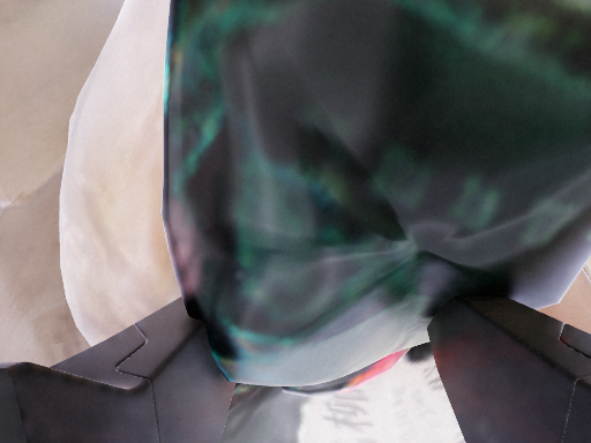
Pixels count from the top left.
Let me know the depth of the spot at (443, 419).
14.3 cm
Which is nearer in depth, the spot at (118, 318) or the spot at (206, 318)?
The spot at (206, 318)
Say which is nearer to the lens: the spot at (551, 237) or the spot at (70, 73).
The spot at (551, 237)
